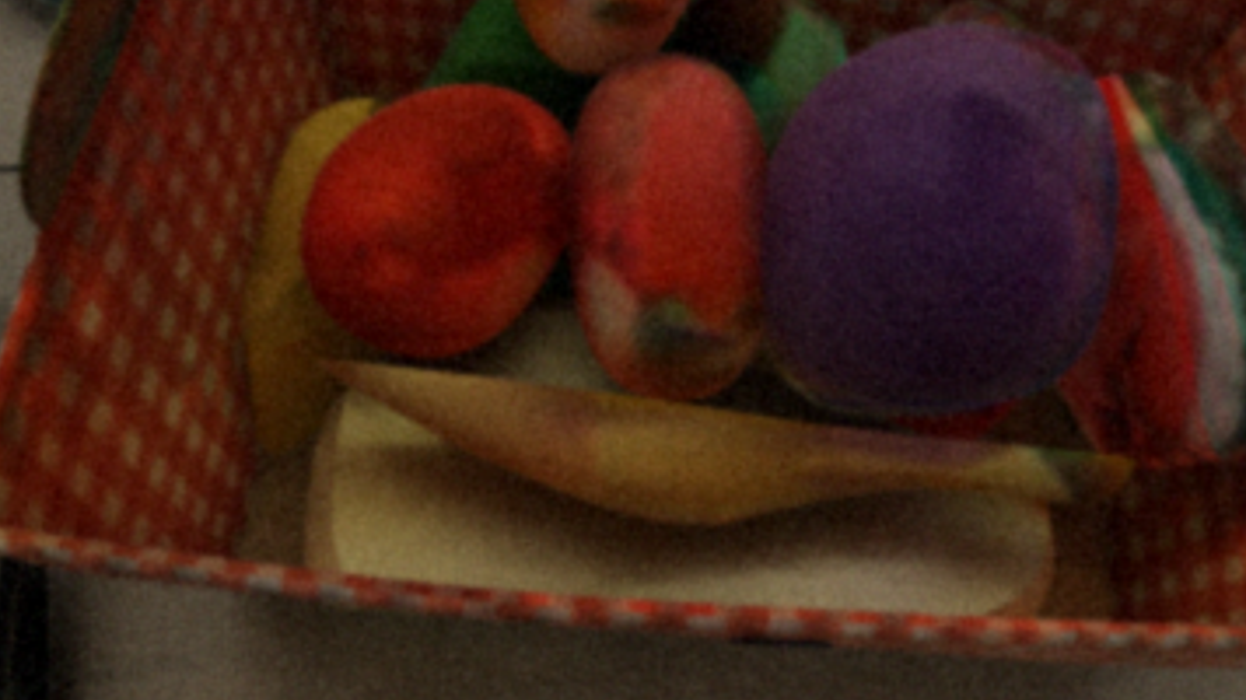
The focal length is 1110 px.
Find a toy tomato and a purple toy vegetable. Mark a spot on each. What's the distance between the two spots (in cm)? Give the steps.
Toy tomato: pixel (390, 229), depth ≈ 19.2 cm
Purple toy vegetable: pixel (957, 169), depth ≈ 17.4 cm
Offset in the image plane ≈ 9.9 cm
Depth offset = 19.2 − 17.4 = 1.8 cm
Total distance = √(offset in the image plane² + depth offset²) = √(9.9² + 1.8²) = 10.1 cm
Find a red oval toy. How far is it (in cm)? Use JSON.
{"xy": [638, 271], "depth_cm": 20.0}
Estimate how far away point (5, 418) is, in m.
0.141
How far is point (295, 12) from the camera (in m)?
0.245
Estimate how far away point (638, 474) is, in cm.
18.9
